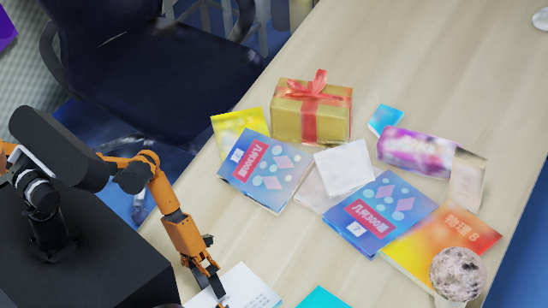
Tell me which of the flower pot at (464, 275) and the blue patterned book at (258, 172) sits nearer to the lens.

the flower pot

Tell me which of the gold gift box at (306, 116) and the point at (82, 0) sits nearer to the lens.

the gold gift box at (306, 116)

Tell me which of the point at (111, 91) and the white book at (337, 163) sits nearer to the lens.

the white book at (337, 163)

